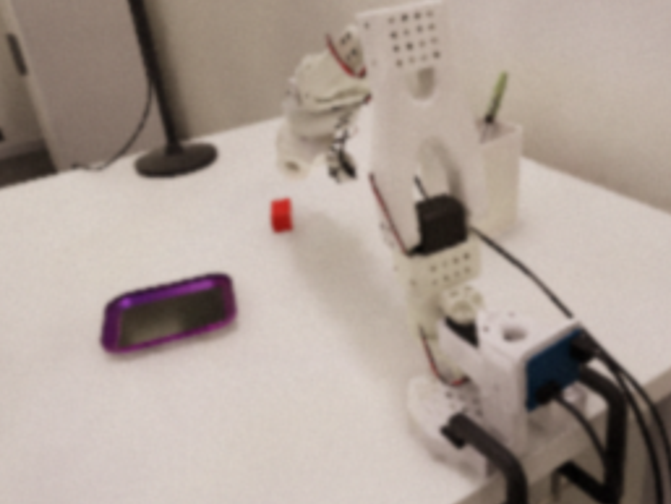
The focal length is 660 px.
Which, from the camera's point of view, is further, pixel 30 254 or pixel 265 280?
pixel 30 254

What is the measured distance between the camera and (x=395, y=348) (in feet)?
1.636

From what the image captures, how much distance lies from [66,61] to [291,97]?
2024 millimetres

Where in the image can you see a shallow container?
(147, 322)

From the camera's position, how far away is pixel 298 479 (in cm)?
40.5

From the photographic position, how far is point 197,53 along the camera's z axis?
211.0cm

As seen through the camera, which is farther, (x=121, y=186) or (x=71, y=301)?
(x=121, y=186)

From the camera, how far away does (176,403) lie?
0.482 meters

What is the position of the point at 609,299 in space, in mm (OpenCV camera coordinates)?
(220, 38, 513)

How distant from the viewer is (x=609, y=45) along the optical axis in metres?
0.668

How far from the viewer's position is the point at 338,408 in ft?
1.482

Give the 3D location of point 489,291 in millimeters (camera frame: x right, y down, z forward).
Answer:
(130, 33, 547)

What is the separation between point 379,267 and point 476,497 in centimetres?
26.1

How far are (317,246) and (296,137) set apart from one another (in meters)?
0.121

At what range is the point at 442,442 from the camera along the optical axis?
391mm

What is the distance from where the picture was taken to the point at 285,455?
42.3 centimetres

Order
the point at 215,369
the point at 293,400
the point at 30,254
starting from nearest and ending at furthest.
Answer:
the point at 293,400, the point at 215,369, the point at 30,254

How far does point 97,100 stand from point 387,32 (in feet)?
7.311
